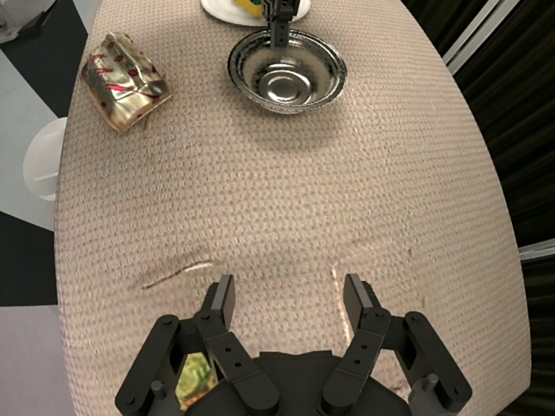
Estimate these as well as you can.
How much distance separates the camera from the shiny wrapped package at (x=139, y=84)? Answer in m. 0.260 m.
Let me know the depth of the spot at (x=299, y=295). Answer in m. About 0.260 m.
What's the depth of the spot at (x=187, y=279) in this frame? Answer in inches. Close to 9.9 in.
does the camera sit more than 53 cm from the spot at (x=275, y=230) no
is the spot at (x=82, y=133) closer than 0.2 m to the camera no
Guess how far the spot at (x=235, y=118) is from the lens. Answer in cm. The spot at (x=235, y=118) sits about 30.3 cm away.
